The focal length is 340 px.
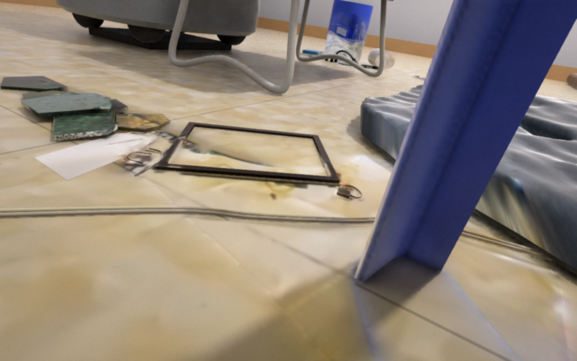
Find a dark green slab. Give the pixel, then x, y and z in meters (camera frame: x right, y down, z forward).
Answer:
[79, 126], at (-0.214, -0.056, 0.350)

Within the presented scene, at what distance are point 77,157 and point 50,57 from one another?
520mm

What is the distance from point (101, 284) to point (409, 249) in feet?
0.61

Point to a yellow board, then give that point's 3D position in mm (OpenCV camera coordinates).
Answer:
[129, 125], at (-177, -61, 380)

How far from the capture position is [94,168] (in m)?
0.29

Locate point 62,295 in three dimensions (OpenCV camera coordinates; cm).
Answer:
(-11.0, 5.6, 16.7)

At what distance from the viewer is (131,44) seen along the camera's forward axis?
100.3cm

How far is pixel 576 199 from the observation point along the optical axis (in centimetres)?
26.7

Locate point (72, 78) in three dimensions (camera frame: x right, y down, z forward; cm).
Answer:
(-35.0, -16.6, 55.5)

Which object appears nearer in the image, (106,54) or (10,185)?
(10,185)

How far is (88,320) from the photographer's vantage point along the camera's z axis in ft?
0.51

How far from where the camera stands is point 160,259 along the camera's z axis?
0.20 meters

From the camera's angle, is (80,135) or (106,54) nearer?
(80,135)

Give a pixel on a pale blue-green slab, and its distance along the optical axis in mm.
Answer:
(85, 106), 391 mm

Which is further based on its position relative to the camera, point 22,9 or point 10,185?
point 22,9

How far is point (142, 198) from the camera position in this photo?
0.26 m

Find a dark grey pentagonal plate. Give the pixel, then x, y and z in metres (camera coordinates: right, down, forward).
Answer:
[36,84], at (-0.350, -0.133, 0.473)

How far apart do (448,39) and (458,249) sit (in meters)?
0.17

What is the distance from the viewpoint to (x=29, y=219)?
0.708 feet

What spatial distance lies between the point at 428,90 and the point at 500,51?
0.05 meters

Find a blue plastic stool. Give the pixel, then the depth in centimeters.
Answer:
(501, 74), 16.9 centimeters

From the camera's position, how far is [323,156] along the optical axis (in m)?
0.38
